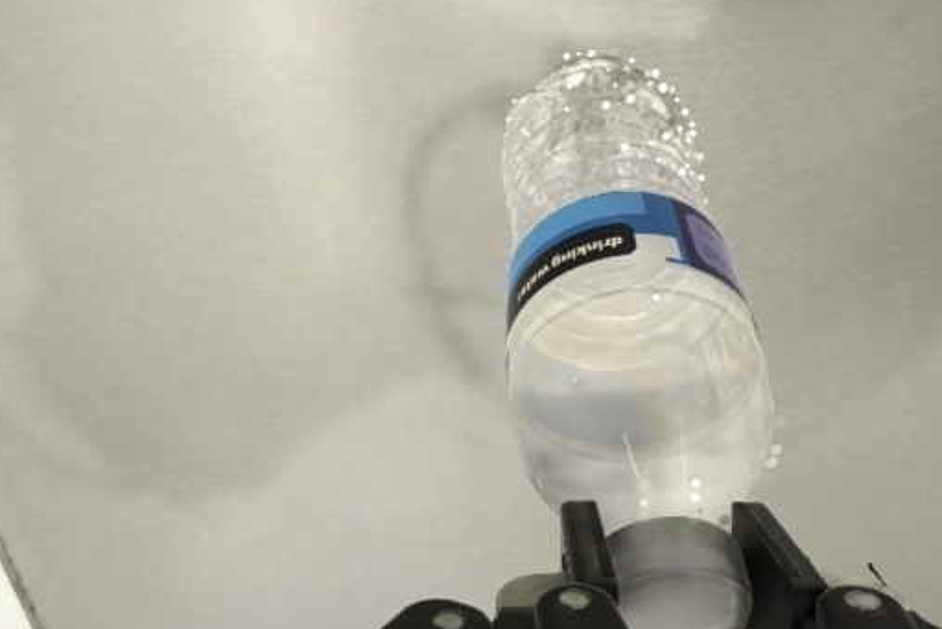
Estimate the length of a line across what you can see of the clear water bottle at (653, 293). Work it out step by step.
True size ≈ 5.8 cm
Edges: (505, 339), (735, 269)
Apparent size = √((735 − 505)² + (339 − 269)²) = 240 px
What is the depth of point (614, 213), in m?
0.199
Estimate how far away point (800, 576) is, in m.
0.129
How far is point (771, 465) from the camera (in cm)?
17.4
